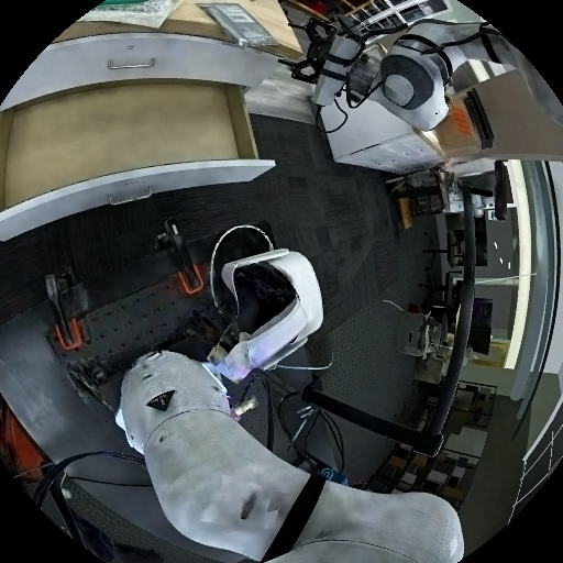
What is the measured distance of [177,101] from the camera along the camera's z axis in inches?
18.83

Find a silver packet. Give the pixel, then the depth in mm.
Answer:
[256,34], 287 mm

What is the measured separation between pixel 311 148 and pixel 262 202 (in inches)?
28.63

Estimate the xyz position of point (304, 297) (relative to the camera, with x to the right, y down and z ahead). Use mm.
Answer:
(38, 27, 386)

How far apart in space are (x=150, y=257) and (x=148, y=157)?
1.146 ft

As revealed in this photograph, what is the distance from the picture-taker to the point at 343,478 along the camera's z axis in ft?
1.297

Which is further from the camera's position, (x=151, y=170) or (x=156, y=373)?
(x=151, y=170)

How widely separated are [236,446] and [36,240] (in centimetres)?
120.5

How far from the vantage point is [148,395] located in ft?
0.652

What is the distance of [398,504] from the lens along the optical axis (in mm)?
85

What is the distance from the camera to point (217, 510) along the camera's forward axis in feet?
0.287

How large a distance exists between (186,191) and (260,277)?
955 millimetres

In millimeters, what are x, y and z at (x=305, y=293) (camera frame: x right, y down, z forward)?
(40, 20, 388)

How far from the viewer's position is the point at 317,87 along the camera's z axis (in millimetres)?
278

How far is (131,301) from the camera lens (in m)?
0.282

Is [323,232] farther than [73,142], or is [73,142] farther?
[323,232]

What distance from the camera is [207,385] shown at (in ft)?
0.804

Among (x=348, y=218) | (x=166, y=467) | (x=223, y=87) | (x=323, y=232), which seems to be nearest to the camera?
(x=166, y=467)
